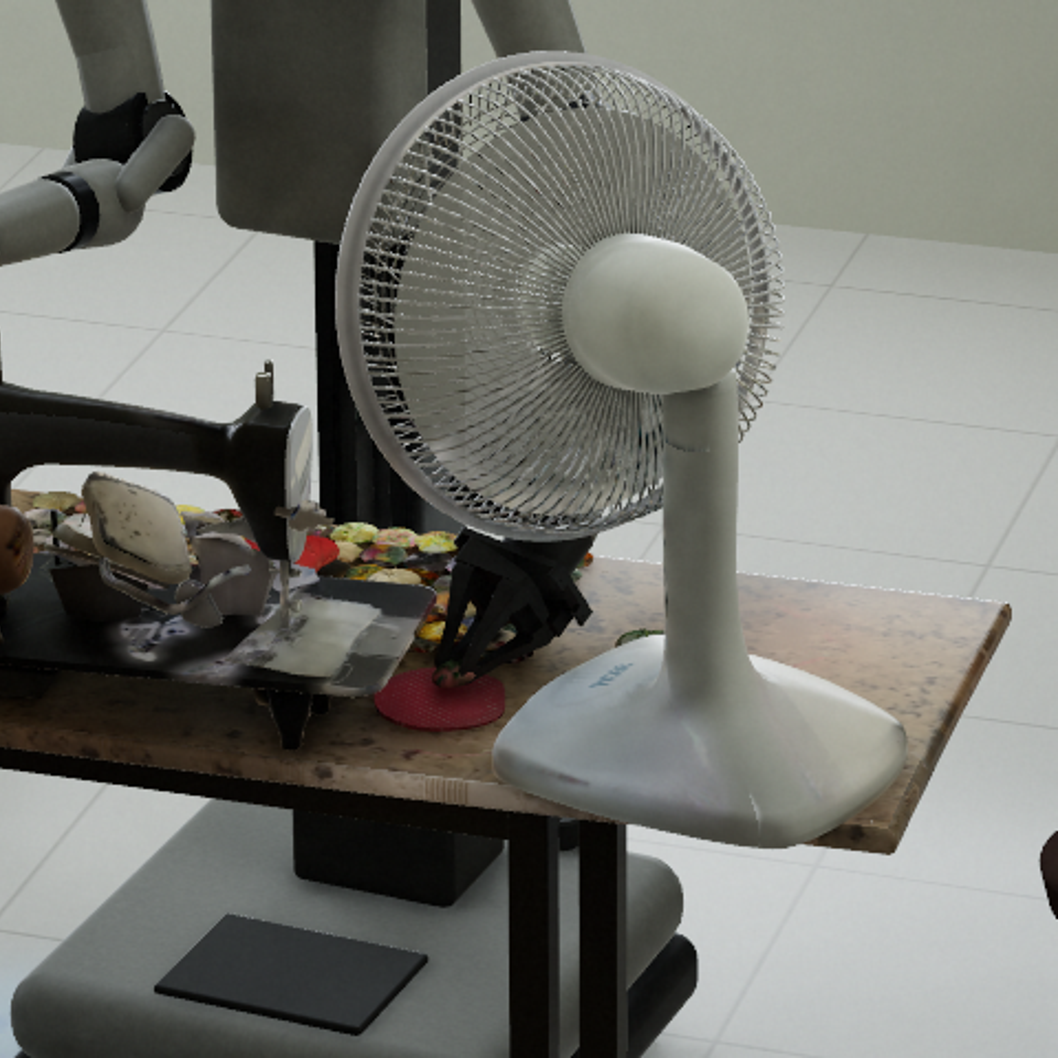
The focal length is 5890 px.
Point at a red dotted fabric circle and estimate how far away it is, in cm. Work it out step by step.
Position in the image: (415, 704)
Edges: (374, 699), (504, 699)
Size in pixels = 504 - 374 = 130 px
True size: about 9.6 cm
Distance from the camera = focal length * true size / size in pixels = 5890 * 9.6 / 130 = 435.0 cm
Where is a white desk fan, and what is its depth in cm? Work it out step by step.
Position in the image: (660, 353)
Edges: (497, 60), (699, 839)
Size in pixels = sqrt((699 - 497)^2 + (839 - 60)^2) = 805 px
True size: about 56.5 cm
Distance from the camera = focal length * true size / size in pixels = 5890 * 56.5 / 805 = 413.4 cm
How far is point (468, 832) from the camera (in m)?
4.249
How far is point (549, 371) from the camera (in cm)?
410.9
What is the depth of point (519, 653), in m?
4.359
